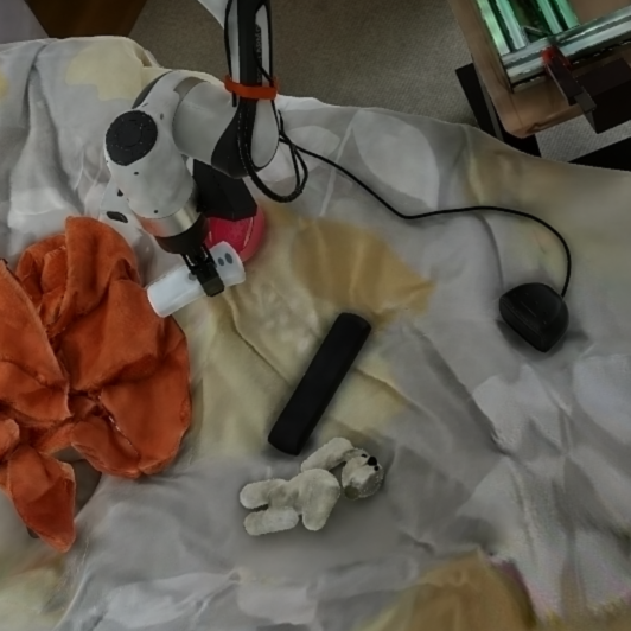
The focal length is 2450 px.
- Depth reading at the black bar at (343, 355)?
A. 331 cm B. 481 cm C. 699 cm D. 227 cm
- A
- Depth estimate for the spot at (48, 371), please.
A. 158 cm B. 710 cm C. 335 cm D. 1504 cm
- C
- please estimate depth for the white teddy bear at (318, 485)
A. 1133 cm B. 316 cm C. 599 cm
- B
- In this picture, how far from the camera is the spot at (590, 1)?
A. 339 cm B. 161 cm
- A
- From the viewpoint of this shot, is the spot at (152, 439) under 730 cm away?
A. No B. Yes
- B
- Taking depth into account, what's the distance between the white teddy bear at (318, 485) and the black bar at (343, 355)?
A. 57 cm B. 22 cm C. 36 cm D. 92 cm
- B
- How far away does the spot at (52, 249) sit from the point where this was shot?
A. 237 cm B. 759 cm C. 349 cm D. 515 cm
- C
